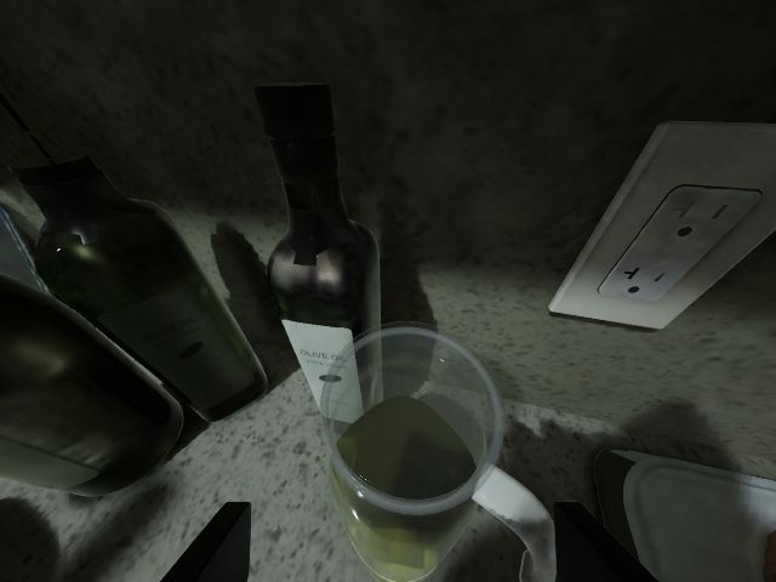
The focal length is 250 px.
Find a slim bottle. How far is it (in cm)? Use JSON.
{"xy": [327, 286], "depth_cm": 11.7}
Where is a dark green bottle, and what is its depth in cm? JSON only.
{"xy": [85, 223], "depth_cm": 13.9}
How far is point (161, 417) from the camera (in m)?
0.233
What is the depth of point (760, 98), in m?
0.100
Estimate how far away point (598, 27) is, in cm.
9.9
